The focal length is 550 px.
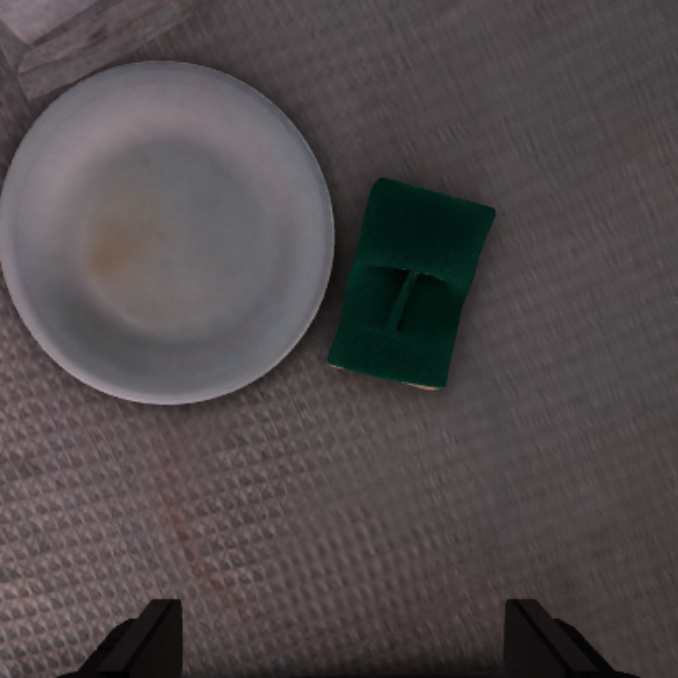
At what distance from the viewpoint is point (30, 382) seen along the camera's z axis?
0.303m

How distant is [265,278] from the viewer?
1.007ft

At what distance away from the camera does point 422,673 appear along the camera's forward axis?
29.4cm

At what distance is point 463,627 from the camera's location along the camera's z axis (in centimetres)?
29.8

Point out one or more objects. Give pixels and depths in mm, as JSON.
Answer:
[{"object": "white plate", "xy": [135, 229], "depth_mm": 307}]

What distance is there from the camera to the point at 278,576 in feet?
0.979

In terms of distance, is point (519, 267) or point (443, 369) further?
point (519, 267)

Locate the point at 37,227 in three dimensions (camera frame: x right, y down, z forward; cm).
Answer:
(-16.0, -5.6, 30.0)

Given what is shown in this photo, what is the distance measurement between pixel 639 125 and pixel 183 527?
0.334m

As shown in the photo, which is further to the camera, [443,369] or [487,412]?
[487,412]

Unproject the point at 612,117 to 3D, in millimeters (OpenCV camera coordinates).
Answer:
(148, -116, 319)

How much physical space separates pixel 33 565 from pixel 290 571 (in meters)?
0.146

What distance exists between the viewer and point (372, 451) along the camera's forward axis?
0.304m

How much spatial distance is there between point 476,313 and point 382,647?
0.198m

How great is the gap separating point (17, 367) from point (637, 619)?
0.380 m

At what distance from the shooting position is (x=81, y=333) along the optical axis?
29.5 centimetres

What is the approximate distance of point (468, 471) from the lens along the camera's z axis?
0.304 metres
